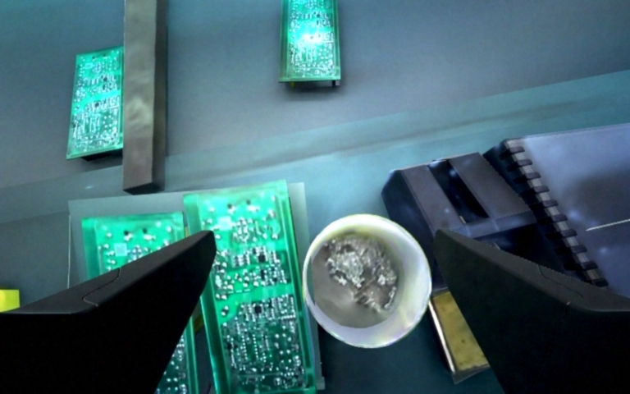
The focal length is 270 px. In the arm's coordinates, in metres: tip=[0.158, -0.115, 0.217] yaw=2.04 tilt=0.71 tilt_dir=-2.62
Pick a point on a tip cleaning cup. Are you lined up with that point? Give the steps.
Tip cleaning cup: pixel (381, 264)
Going straight down, the gripper lands at: (327, 271)
Gap right in the picture ≈ 0.055 m
Gap up in the picture ≈ 0.006 m
Picture right, in the arm's axes = (cos(yaw), sin(yaw)) = (cos(2.04), sin(2.04)) = (-0.452, 0.892)
Picture up, in the arm's axes = (-sin(yaw), cos(yaw)) = (-0.892, -0.452)
Move = gap right * picture right + gap up * picture up = 0.055 * (-0.452, 0.892) + 0.006 * (-0.892, -0.452) = (-0.030, 0.046) m
Target = tip + move = (0.158, -0.115) + (-0.030, 0.046) = (0.128, -0.069) m
Length of the move = sqrt((-0.030)^2 + 0.046^2) = 0.055 m
Lined up (within 0.02 m)? 0.055 >= 0.02, so no
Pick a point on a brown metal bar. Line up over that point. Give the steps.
Brown metal bar: pixel (143, 83)
Going straight down, the gripper lands at: (327, 271)
Gap right in the picture ≈ -0.241 m
Gap up in the picture ≈ 0.247 m
Picture right, in the arm's axes = (cos(yaw), sin(yaw)) = (cos(2.04), sin(2.04)) = (-0.452, 0.892)
Picture up, in the arm's axes = (-sin(yaw), cos(yaw)) = (-0.892, -0.452)
Move = gap right * picture right + gap up * picture up = -0.241 * (-0.452, 0.892) + 0.247 * (-0.892, -0.452) = (-0.111, -0.327) m
Target = tip + move = (0.158, -0.115) + (-0.111, -0.327) = (0.047, -0.442) m
Length of the move = sqrt((-0.111)^2 + (-0.327)^2) = 0.345 m
Already lined up (within 0.02 m)? 0.345 >= 0.02, so no
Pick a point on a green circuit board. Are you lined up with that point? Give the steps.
Green circuit board: pixel (308, 20)
Going straight down, the gripper lands at: (327, 271)
Gap right in the picture ≈ -0.021 m
Gap up in the picture ≈ 0.355 m
Picture right, in the arm's axes = (cos(yaw), sin(yaw)) = (cos(2.04), sin(2.04)) = (-0.452, 0.892)
Picture up, in the arm's axes = (-sin(yaw), cos(yaw)) = (-0.892, -0.452)
Move = gap right * picture right + gap up * picture up = -0.021 * (-0.452, 0.892) + 0.355 * (-0.892, -0.452) = (-0.307, -0.179) m
Target = tip + move = (0.158, -0.115) + (-0.307, -0.179) = (-0.149, -0.294) m
Length of the move = sqrt((-0.307)^2 + (-0.179)^2) = 0.355 m
Lined up (within 0.02 m)? 0.355 >= 0.02, so no
